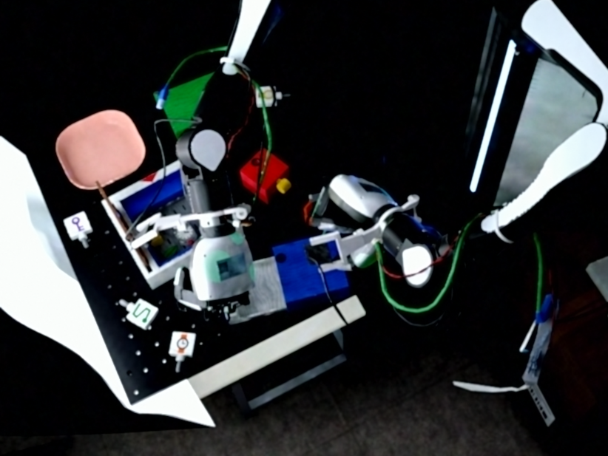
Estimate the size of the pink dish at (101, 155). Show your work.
Actual size ≈ 13.2 cm
Edges: (63, 167), (137, 132)
Apparent size = √((137 − 63)² + (167 − 132)²) = 82 px
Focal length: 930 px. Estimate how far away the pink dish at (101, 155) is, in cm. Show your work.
Distance = focal length × actual size / apparent size = 930 × 13.2 / 82 = 149.7 cm
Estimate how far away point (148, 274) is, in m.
1.420
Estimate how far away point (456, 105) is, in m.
2.213
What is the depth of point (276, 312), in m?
1.438
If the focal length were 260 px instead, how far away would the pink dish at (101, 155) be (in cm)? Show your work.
Distance = focal length × actual size / apparent size = 260 × 13.2 / 82 = 41.9 cm
